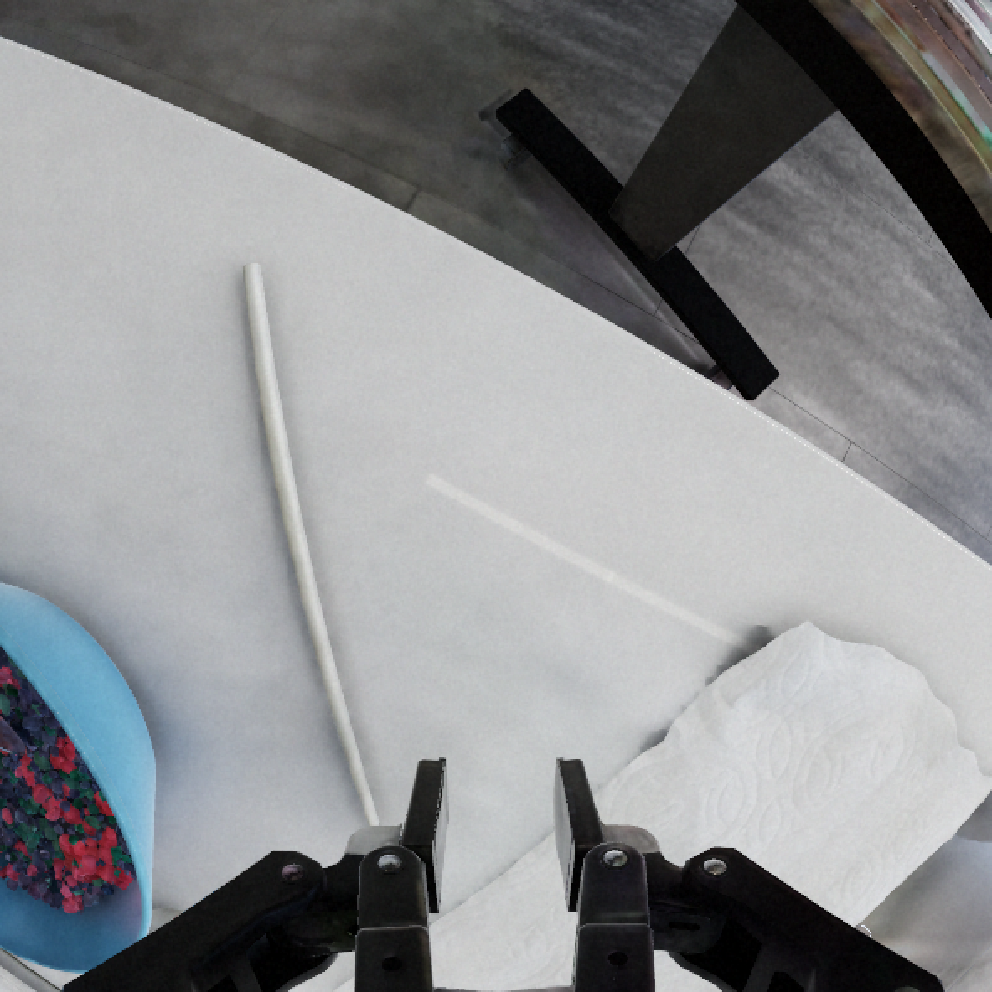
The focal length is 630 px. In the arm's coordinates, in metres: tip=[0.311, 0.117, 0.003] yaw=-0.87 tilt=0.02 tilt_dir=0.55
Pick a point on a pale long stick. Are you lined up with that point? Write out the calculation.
Pale long stick: at (332, 676)
Going straight down, the gripper lands at: (495, 699)
Gap right in the image ≈ -0.054 m
Gap up in the image ≈ 0.009 m
Image right, in the arm's axes = (cos(yaw), sin(yaw)) = (cos(-0.87), sin(-0.87)) = (0.645, -0.764)
Image up, in the arm's axes = (-sin(yaw), cos(yaw)) = (0.764, 0.645)
Move = gap right * image right + gap up * image up = -0.054 * (0.645, -0.764) + 0.009 * (0.764, 0.645) = (-0.028, 0.047) m
Target = tip + move = (0.311, 0.117) + (-0.028, 0.047) = (0.283, 0.164) m
Length of the move = sqrt((-0.028)^2 + 0.047^2) = 0.055 m
Lined up (within 0.02 m)? 0.055 >= 0.02, so no
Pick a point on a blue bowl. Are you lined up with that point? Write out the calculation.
Blue bowl: at (34, 634)
Going straight down, the gripper lands at: (495, 699)
Gap right in the image ≈ -0.142 m
Gap up in the image ≈ 0.029 m
Image right, in the arm's axes = (cos(yaw), sin(yaw)) = (cos(-0.87), sin(-0.87)) = (0.645, -0.764)
Image up, in the arm's axes = (-sin(yaw), cos(yaw)) = (0.764, 0.645)
Move = gap right * image right + gap up * image up = -0.142 * (0.645, -0.764) + 0.029 * (0.764, 0.645) = (-0.069, 0.127) m
Target = tip + move = (0.311, 0.117) + (-0.069, 0.127) = (0.242, 0.244) m
Length of the move = sqrt((-0.069)^2 + 0.127^2) = 0.145 m
Lined up (within 0.02 m)? 0.145 >= 0.02, so no
